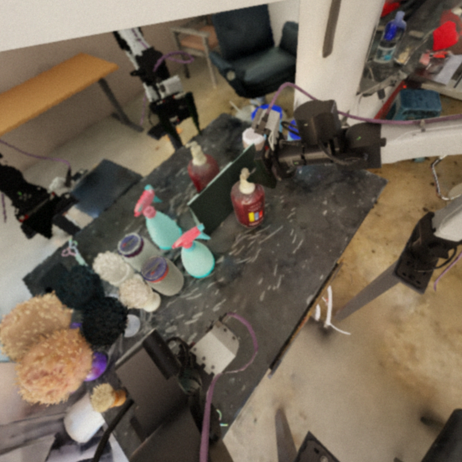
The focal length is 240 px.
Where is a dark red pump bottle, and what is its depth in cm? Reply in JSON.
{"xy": [252, 196], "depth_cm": 67.5}
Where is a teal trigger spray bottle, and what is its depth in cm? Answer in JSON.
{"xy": [198, 267], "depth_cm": 66.0}
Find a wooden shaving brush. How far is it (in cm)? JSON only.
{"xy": [105, 396], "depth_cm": 51.0}
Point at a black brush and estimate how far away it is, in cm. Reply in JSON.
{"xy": [110, 319], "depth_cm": 52.3}
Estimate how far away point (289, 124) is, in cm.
48.8
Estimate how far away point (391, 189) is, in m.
1.998
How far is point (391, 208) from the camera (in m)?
1.900
